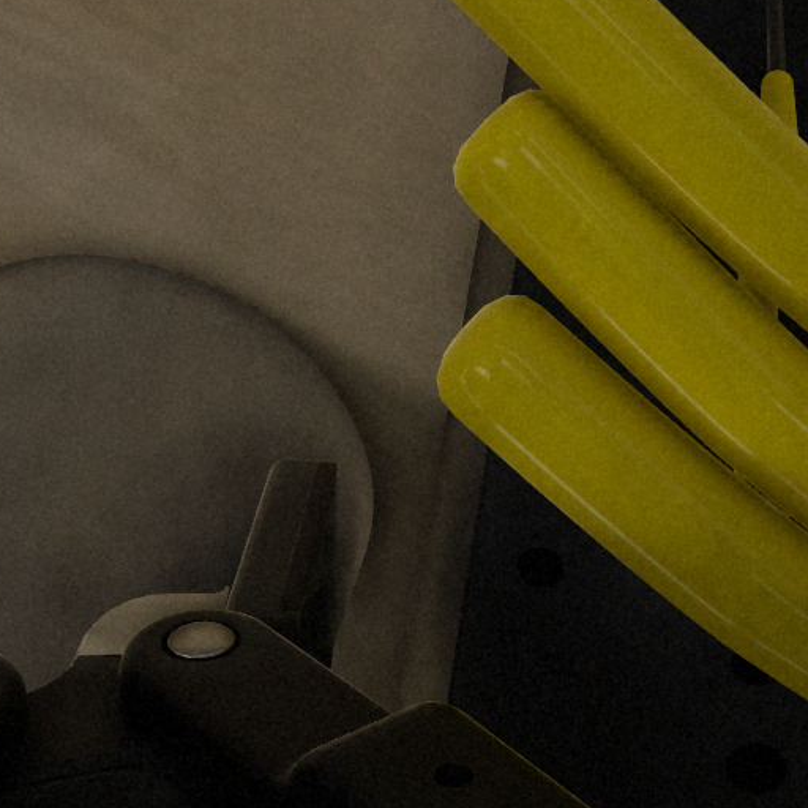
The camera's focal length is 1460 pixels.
- Give the lateral move that would center the gripper on the spot at (185, 119).
[A] 77 mm to the left
[B] 77 mm to the right
- A
- What advance is still needed to bring the fingertips level with the spot at (185, 119)?
[A] 306 mm
[B] 523 mm
[C] 104 mm
[D] 179 mm
- C
